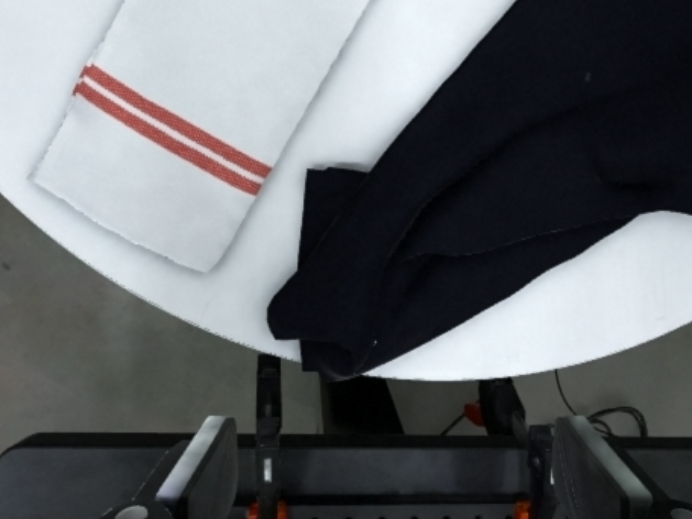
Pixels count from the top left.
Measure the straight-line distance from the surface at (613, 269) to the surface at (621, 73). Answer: 155mm or so.
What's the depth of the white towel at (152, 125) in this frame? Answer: I'd estimate 345mm.
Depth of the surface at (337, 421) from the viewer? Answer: 683mm.
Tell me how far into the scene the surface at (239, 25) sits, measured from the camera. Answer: It's about 333mm away.
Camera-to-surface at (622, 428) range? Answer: About 1309mm from the camera.
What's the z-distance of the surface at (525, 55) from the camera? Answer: Looks like 347mm.
